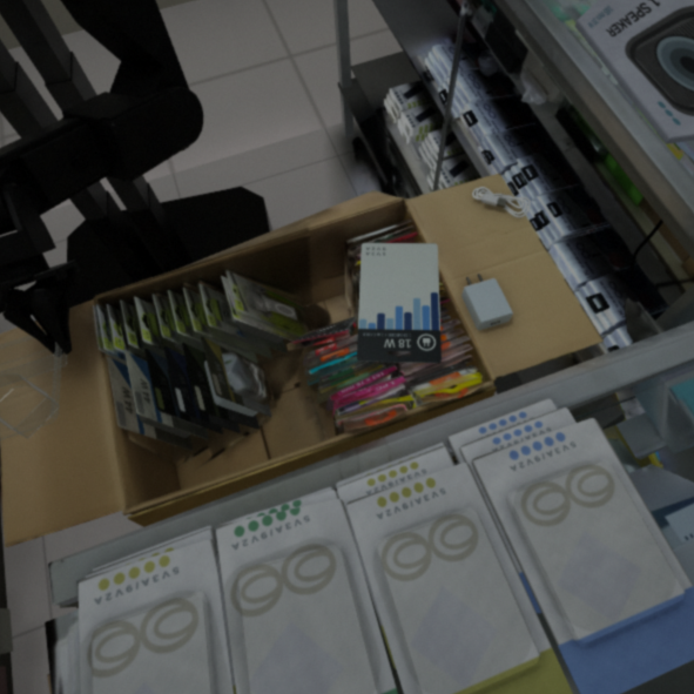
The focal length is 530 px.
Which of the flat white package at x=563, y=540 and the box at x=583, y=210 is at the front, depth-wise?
flat white package

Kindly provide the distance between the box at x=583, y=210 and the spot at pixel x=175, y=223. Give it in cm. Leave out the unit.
114.4

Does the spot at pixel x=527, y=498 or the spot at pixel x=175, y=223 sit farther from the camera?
spot at pixel x=175, y=223

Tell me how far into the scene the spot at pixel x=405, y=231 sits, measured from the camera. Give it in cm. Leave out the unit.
77.5

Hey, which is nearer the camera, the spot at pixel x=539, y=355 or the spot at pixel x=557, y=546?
spot at pixel x=557, y=546

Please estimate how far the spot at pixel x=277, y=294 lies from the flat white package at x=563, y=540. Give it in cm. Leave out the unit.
60.5

